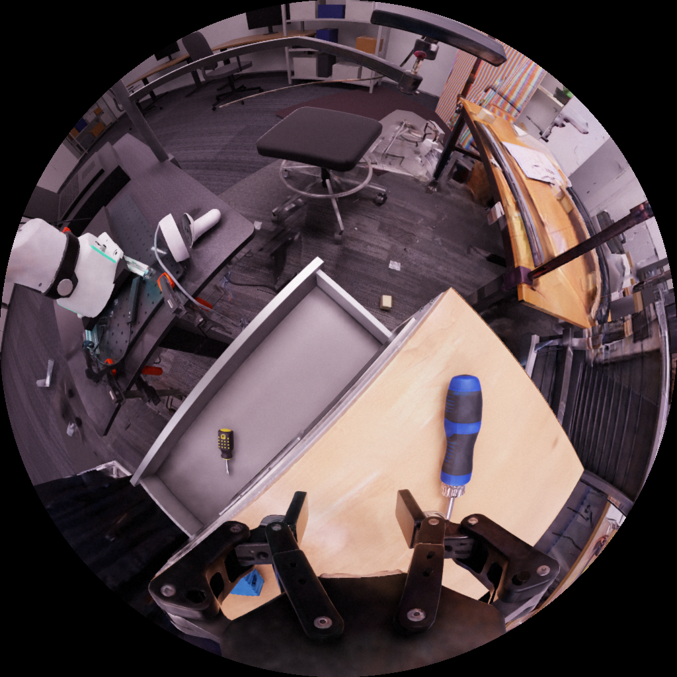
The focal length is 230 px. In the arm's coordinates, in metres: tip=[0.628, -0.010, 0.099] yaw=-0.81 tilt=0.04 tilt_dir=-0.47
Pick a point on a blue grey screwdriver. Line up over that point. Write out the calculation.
Blue grey screwdriver: pixel (457, 434)
Going straight down, the gripper lands at: (344, 457)
Error right in the picture ≈ 0.106 m
Error up in the picture ≈ 0.025 m
Picture right, in the arm's axes = (cos(yaw), sin(yaw)) = (cos(-0.81), sin(-0.81)) = (0.689, -0.724)
Picture up, in the arm's axes = (-sin(yaw), cos(yaw)) = (0.724, 0.689)
Move = error right × picture right + error up × picture up = 0.106 × (0.689, -0.724) + 0.025 × (0.724, 0.689) = (0.091, -0.060) m
Target = tip + move = (0.628, -0.010) + (0.091, -0.060) = (0.719, -0.070) m
Length of the move = √(0.091² + (-0.060)²) = 0.109 m
Lined up to begin with (within 0.02 m)? 0.109 ≥ 0.02, so no
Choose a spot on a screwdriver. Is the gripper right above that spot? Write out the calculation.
Screwdriver: pixel (223, 439)
Going straight down, the gripper lands at: (344, 457)
Error right in the picture ≈ -0.215 m
Error up in the picture ≈ -0.046 m (measured in the arm's xy plane; from this camera angle, the point appears above the landing spot)
Picture right, in the arm's axes = (cos(yaw), sin(yaw)) = (cos(-0.81), sin(-0.81)) = (0.689, -0.724)
Picture up, in the arm's axes = (-sin(yaw), cos(yaw)) = (0.724, 0.689)
Move = error right × picture right + error up × picture up = -0.215 × (0.689, -0.724) + (-0.046) × (0.724, 0.689) = (-0.181, 0.124) m
Target = tip + move = (0.628, -0.010) + (-0.181, 0.124) = (0.447, 0.114) m
Length of the move = √((-0.181)² + 0.124²) = 0.219 m
Lined up (within 0.02 m)? 0.219 ≥ 0.02, so no
